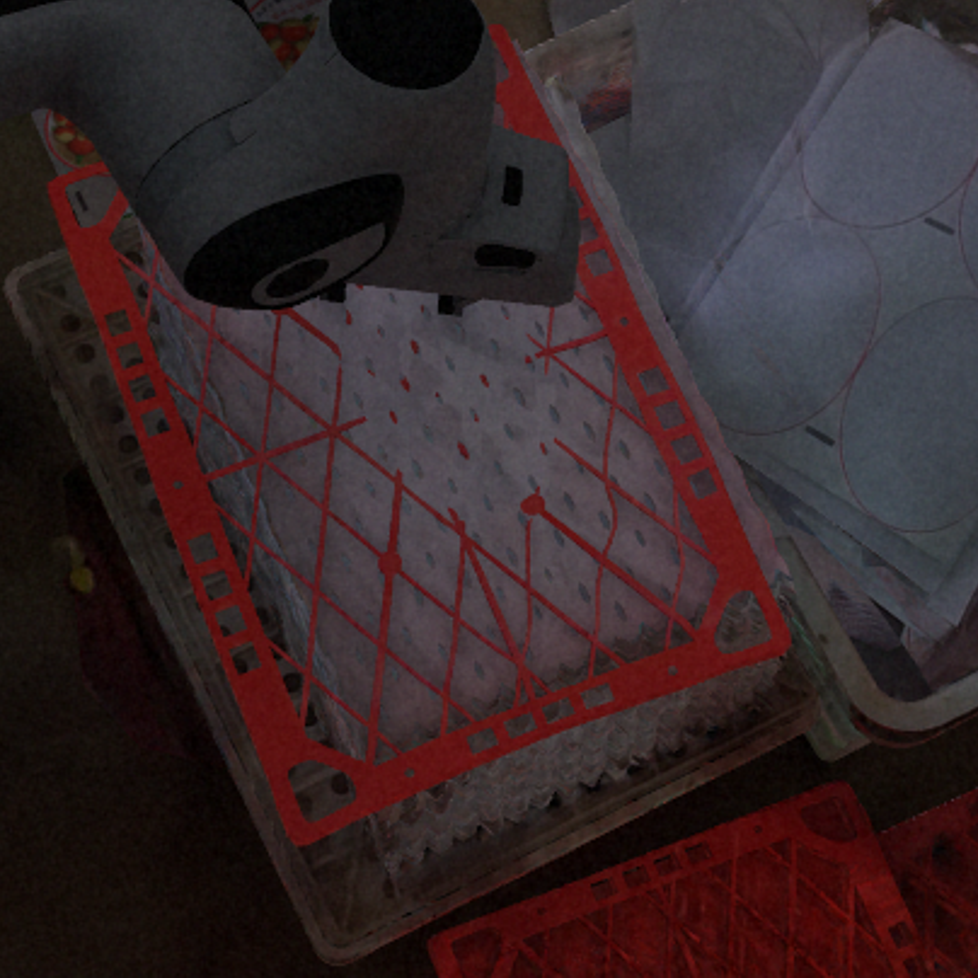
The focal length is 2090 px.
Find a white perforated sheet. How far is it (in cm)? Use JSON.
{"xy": [480, 400], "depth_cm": 118.2}
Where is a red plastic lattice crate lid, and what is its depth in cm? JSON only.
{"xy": [630, 686], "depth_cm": 112.9}
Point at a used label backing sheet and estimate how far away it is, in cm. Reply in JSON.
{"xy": [913, 366], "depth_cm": 134.9}
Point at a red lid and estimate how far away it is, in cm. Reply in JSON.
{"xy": [792, 826], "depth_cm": 132.6}
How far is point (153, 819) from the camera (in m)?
1.56
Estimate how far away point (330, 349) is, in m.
1.19
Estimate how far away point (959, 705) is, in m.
1.28
